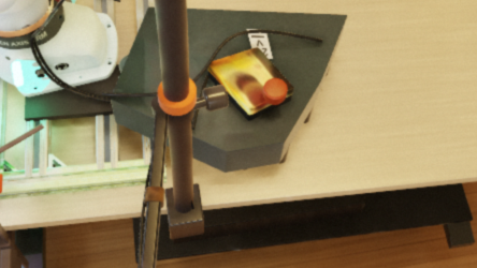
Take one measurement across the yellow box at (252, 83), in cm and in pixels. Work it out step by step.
Physical span ≈ 11.5 cm
Opposite edges: (228, 56), (274, 108)
Span in pixels = √((274 − 228)² + (108 − 56)²) = 69 px
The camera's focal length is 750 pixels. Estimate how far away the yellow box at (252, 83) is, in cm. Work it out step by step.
Distance from the camera = focal length × physical span ÷ span in pixels = 750 × 11.5 ÷ 69 = 125.0 cm
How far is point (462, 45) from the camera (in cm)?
158.0
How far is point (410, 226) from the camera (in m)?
1.968
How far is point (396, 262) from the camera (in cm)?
204.8
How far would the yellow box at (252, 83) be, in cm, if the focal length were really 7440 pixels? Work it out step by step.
Distance from the camera = focal length × physical span ÷ span in pixels = 7440 × 11.5 ÷ 69 = 1240.0 cm
